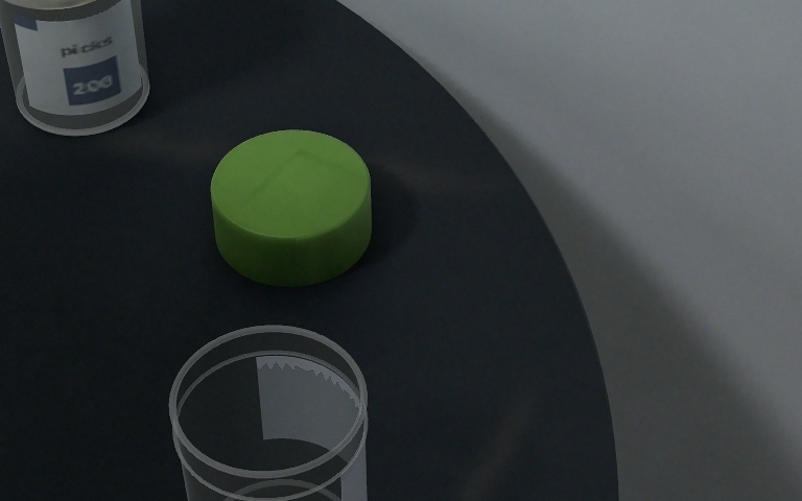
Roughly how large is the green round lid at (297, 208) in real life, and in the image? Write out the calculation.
Physical size ≈ 4.8 cm
Edge pixels: (213, 211), (370, 206)
Size in pixels = √((370 − 213)² + (211 − 206)²) = 157 px
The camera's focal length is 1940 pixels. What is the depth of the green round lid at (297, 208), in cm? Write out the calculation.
Distance from the camera = focal length × physical size / size in pixels = 1940 × 4.8 / 157 = 59.3 cm
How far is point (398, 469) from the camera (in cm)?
54.9
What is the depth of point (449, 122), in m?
0.653
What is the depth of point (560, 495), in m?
0.543
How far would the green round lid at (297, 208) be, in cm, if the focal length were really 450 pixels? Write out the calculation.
Distance from the camera = focal length × physical size / size in pixels = 450 × 4.8 / 157 = 13.8 cm
